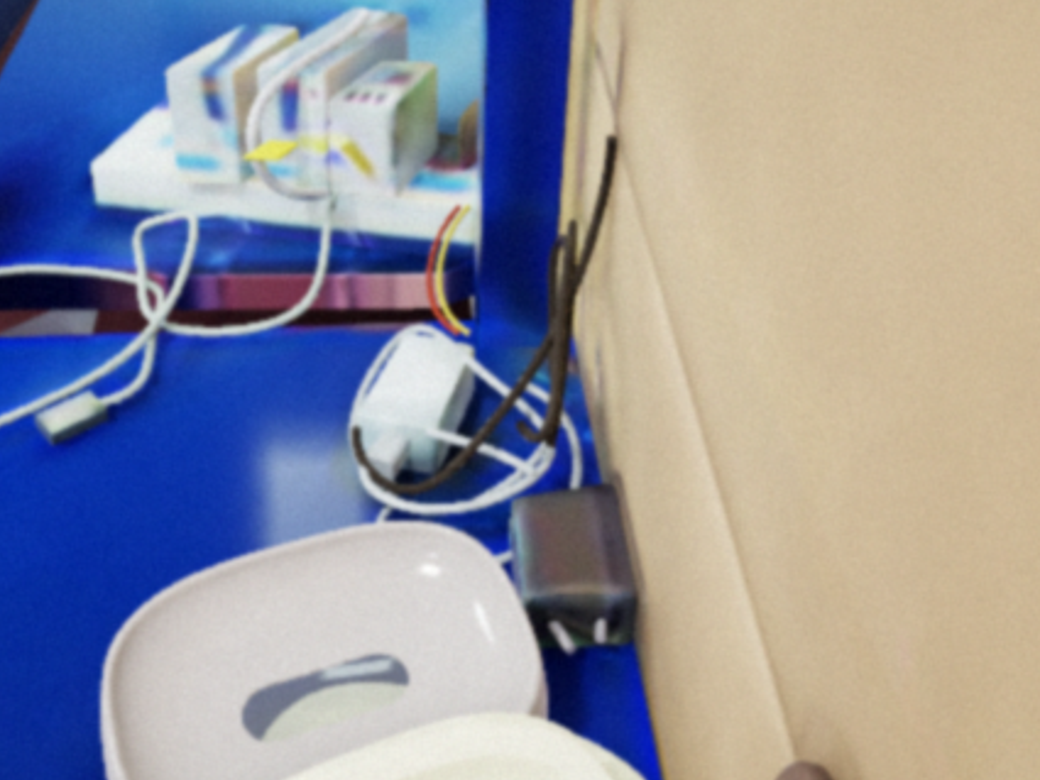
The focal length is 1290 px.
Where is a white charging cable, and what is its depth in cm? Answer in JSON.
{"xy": [515, 485], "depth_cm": 49.9}
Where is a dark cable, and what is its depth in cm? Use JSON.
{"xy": [422, 490], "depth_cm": 50.1}
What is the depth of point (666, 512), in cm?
40.9
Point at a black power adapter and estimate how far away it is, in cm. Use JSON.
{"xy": [583, 546], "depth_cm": 47.4}
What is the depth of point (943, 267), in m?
0.199
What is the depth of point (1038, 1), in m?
0.169
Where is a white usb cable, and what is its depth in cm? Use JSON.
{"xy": [59, 421], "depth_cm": 55.6}
